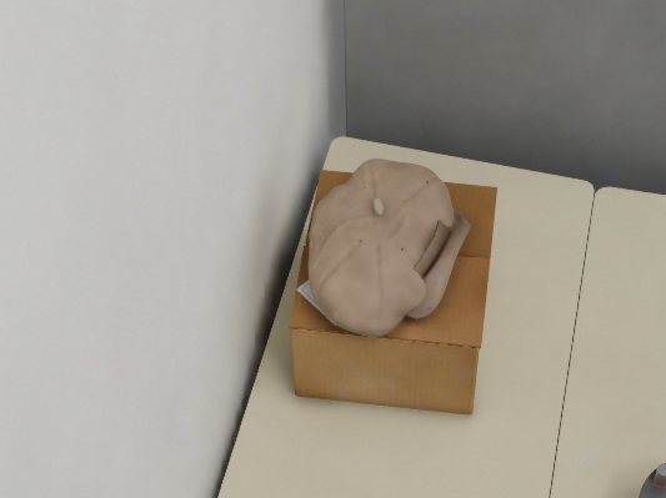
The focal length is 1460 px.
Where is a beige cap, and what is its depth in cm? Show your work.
Pixel: (370, 270)
Edge pixels: (312, 218), (450, 274)
Size in the image = sqrt((450 - 312)^2 + (274 - 218)^2) = 149 px
Physical size ≈ 17.6 cm
Depth = focal length * physical size / size in the image = 1460 * 17.6 / 149 = 172.5 cm
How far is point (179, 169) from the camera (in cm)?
139.8
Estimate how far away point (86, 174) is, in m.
1.126
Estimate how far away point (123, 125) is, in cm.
119.9
